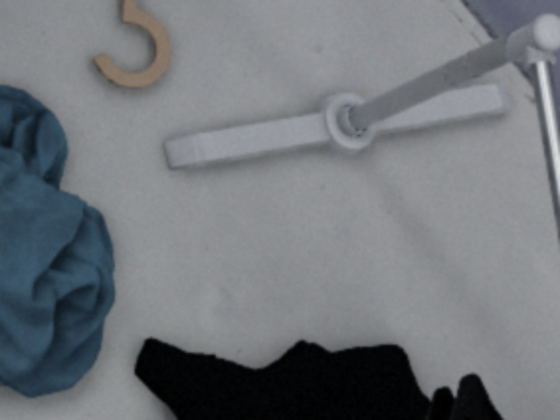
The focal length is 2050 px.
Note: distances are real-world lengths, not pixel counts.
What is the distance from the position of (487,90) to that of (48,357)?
1.797ft

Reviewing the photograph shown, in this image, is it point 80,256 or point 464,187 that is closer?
point 80,256

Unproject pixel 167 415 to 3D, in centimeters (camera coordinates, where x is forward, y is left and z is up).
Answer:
(193.4, 10.6, -19.3)

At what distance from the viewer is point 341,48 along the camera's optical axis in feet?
6.800

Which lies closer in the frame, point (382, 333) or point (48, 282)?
point (48, 282)

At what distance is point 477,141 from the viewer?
2.104 meters

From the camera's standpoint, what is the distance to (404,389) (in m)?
1.984

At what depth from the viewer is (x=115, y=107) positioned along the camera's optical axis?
1.977m

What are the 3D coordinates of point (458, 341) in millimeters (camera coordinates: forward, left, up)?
(2051, -178, -131)

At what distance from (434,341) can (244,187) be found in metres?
0.245

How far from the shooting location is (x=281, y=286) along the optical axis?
6.558 feet

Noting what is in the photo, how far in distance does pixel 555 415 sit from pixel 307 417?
11.40 inches

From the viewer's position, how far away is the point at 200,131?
6.570 ft

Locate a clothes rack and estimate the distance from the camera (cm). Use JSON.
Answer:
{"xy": [388, 113], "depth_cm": 193.7}

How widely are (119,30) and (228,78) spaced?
118mm

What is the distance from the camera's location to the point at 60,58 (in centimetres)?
196.8

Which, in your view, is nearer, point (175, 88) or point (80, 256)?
point (80, 256)

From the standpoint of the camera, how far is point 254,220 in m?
2.003
